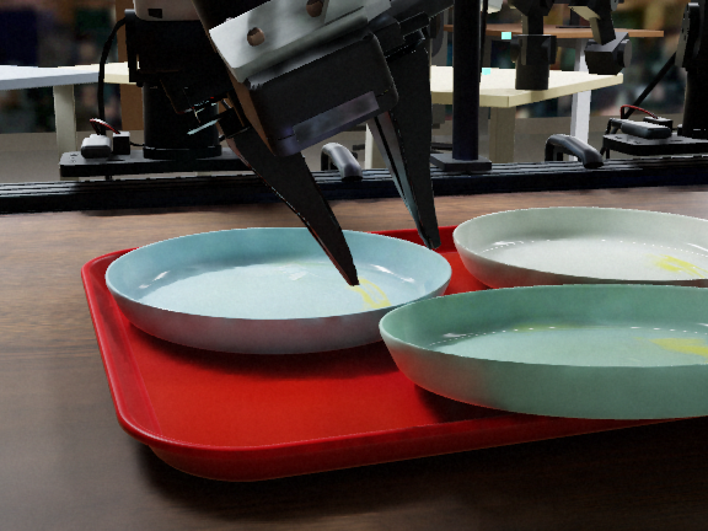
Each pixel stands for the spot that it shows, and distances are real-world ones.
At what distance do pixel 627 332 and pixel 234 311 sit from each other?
0.199 metres

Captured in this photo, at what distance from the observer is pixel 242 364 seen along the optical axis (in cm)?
45.4

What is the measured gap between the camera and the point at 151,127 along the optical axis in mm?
801

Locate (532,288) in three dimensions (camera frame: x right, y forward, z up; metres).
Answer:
(0.092, 0.509, -0.012)

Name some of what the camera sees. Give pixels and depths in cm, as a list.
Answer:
- pale green plate (625,375): 33.0 cm

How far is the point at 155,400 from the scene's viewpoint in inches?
16.25

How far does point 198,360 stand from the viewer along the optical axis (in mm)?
458

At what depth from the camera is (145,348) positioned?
1.554 feet

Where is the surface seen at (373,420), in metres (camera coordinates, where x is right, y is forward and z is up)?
(0.008, 0.395, -0.062)

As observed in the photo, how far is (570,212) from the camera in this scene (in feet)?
2.244

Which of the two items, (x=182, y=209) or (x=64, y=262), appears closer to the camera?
(x=64, y=262)

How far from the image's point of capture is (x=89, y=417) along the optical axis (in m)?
0.403

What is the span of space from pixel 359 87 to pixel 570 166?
2.163 ft

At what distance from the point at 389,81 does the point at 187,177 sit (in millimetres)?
591

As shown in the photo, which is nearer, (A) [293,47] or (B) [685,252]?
(A) [293,47]

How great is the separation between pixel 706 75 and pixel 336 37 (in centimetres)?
70.0

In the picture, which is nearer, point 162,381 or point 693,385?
point 693,385

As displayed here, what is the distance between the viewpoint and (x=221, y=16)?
352mm
